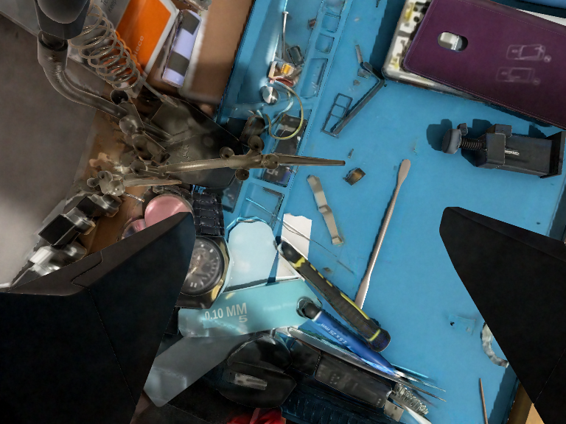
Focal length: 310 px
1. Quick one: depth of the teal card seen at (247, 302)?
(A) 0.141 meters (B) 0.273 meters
B
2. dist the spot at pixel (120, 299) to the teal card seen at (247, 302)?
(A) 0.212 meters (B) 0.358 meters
A
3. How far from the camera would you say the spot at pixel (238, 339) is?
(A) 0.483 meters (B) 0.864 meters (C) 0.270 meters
C
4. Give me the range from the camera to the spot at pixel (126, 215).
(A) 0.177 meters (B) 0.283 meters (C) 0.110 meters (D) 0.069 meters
B
